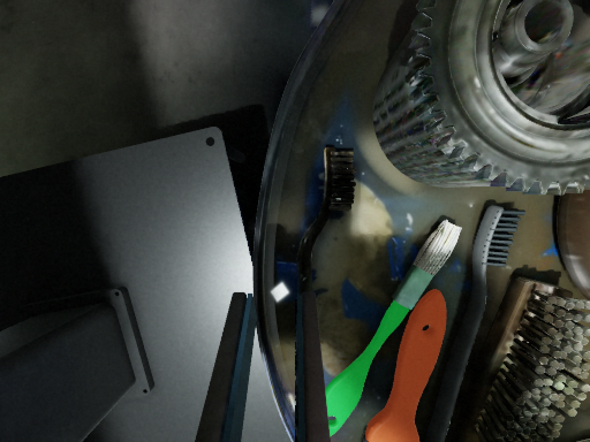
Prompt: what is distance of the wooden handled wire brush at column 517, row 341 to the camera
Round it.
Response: 14 cm

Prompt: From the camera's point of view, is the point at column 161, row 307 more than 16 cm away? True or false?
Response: True

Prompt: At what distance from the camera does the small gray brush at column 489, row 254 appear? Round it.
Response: 15 cm

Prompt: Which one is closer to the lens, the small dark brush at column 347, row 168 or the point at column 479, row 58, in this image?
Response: The point at column 479, row 58

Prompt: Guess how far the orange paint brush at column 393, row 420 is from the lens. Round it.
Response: 16 cm

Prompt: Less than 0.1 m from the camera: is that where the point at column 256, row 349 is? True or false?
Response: False

